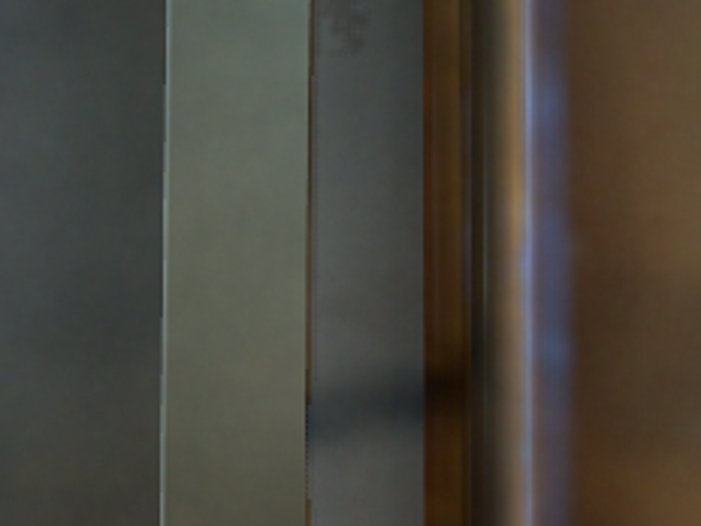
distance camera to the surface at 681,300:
9.8cm
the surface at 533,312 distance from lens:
9.7cm
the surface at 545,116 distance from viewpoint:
10.1cm
